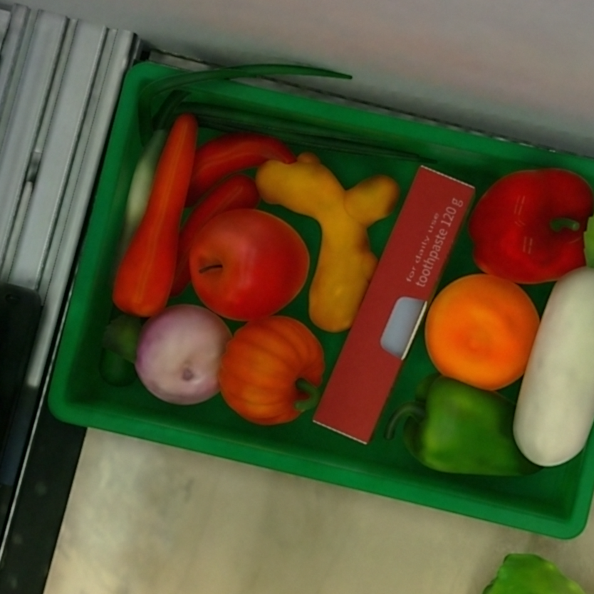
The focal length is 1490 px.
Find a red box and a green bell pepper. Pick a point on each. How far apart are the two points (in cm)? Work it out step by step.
Red box: pixel (419, 248), depth ≈ 100.4 cm
Green bell pepper: pixel (457, 413), depth ≈ 97.7 cm
Gap in the image plane ≈ 11.2 cm
Depth gap = 100.4 − 97.7 = 2.7 cm
Total distance = √(gap in the image plane² + depth gap²) = √(11.2² + 2.7²) = 11.5 cm
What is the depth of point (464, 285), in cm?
99.1
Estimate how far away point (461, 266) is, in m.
1.050
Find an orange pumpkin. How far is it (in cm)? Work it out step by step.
Position in the image: (263, 357)
Edges: (271, 317), (271, 424)
Size in pixels = 424 − 317 = 107 px
True size ≈ 7.3 cm
Depth = focal length × true size ÷ size in pixels = 1490 × 7.3 ÷ 107 = 101.7 cm
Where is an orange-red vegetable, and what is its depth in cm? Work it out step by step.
Position in the image: (157, 243)
Edges: (122, 357), (191, 114)
Size in pixels = √((191 − 122)² + (357 − 114)²) = 253 px
True size ≈ 17.3 cm
Depth = focal length × true size ÷ size in pixels = 1490 × 17.3 ÷ 253 = 101.9 cm
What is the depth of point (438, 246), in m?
1.003
